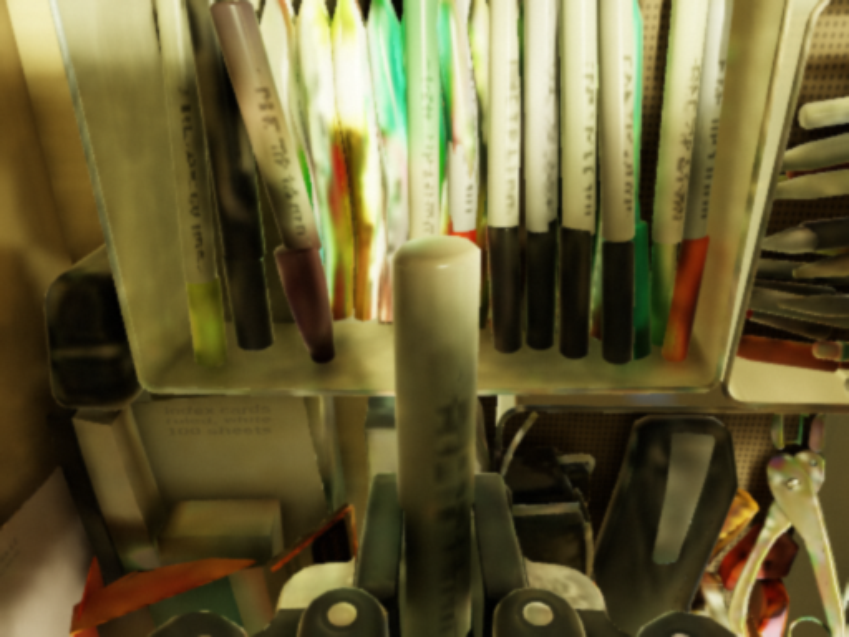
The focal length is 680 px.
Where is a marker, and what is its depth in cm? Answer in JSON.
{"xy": [690, 10], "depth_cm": 21.3}
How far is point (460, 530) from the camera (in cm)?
12.4
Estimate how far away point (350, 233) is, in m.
0.27
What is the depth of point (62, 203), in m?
0.30
